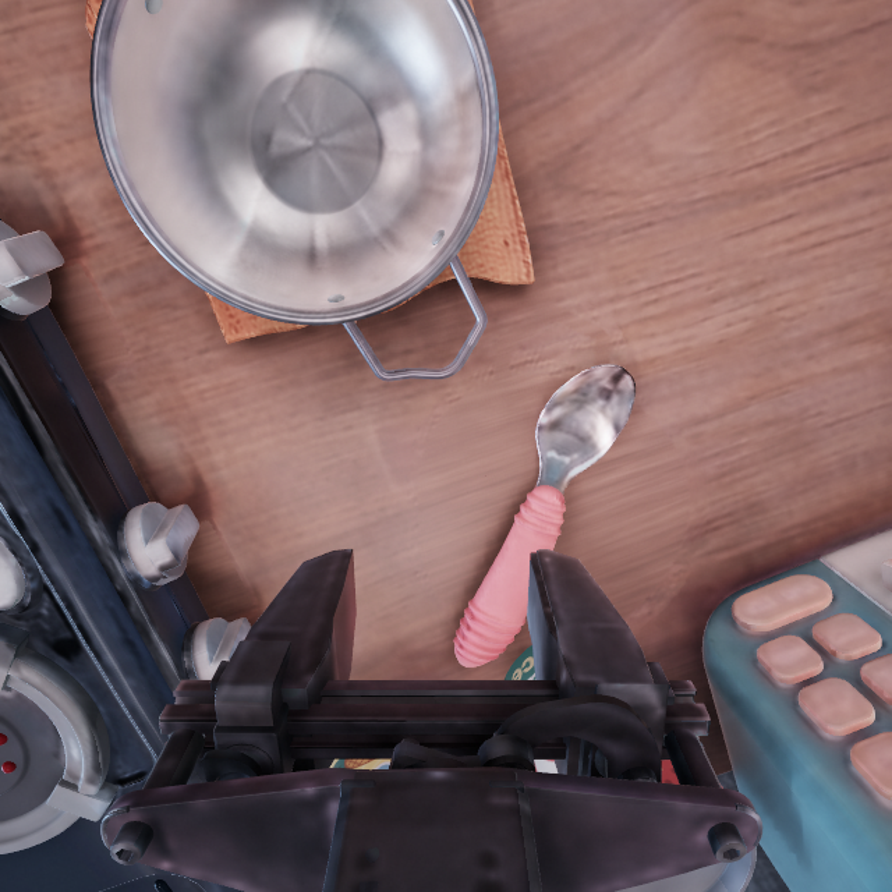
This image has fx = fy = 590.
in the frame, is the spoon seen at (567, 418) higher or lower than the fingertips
The spoon seen at (567, 418) is higher in the frame.

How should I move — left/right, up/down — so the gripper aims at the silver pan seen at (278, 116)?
Approximately 0.047 m to the left and 0.117 m up.

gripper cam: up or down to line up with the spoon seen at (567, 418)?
I'd say up.

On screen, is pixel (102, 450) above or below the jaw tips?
In the frame, pixel (102, 450) is above the jaw tips.

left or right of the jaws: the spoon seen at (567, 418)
Right, no doubt.

